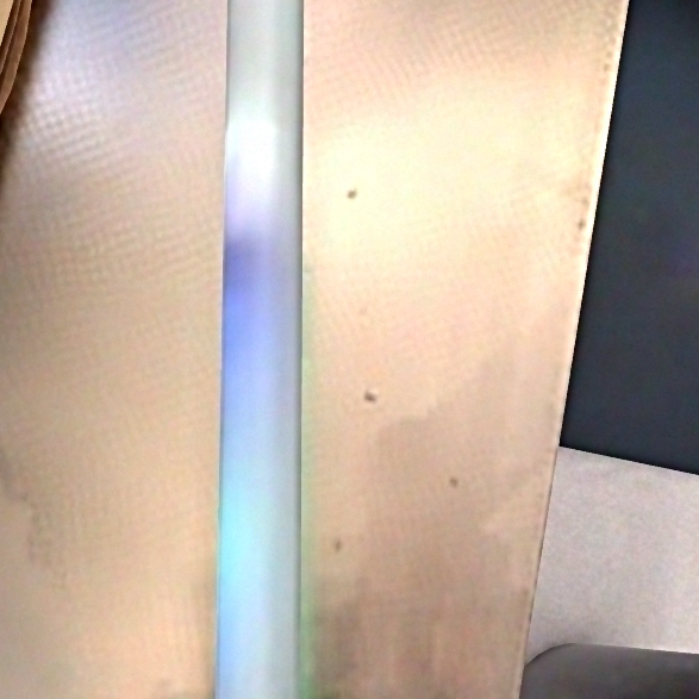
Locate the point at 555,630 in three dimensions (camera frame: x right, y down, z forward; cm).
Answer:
(18.3, 25.2, 79.8)

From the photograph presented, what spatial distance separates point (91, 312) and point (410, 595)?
10.1cm

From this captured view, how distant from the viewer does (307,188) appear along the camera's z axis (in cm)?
23.1

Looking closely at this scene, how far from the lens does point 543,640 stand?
2.607ft

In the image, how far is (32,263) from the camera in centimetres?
21.9

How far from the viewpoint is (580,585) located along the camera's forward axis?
0.812 metres

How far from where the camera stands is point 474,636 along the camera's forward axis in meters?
0.202

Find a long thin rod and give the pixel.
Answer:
(269, 291)

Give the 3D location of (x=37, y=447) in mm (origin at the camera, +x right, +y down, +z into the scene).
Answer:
(-73, 23, 206)

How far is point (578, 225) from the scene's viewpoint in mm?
234

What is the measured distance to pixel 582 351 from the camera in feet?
3.758

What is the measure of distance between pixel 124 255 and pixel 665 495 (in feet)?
2.379

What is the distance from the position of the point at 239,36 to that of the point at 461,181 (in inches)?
3.58

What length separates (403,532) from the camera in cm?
20.8

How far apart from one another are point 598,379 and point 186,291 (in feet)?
3.210
